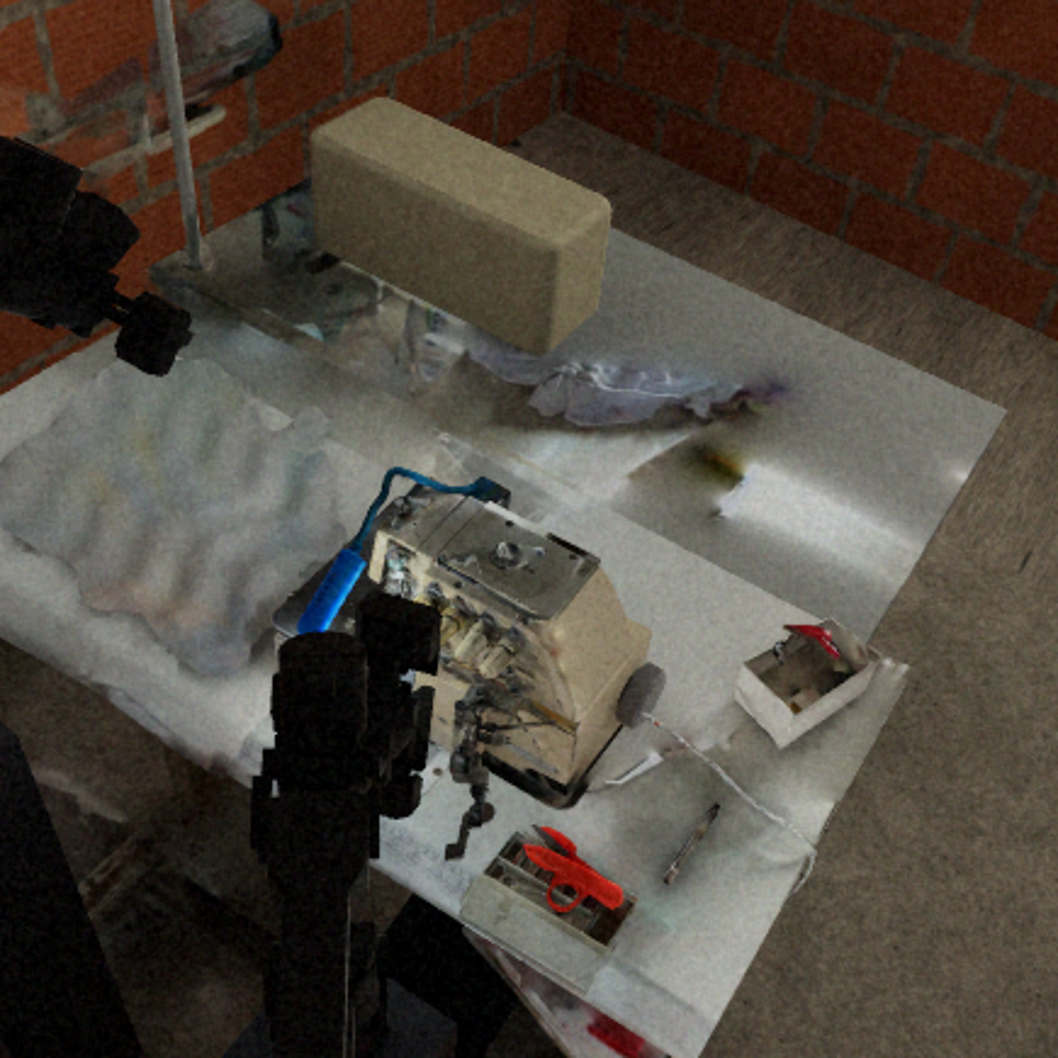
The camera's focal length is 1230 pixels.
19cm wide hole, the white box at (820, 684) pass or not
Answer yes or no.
yes
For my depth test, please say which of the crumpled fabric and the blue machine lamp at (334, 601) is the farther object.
the crumpled fabric
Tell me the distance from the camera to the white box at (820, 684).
130.1cm
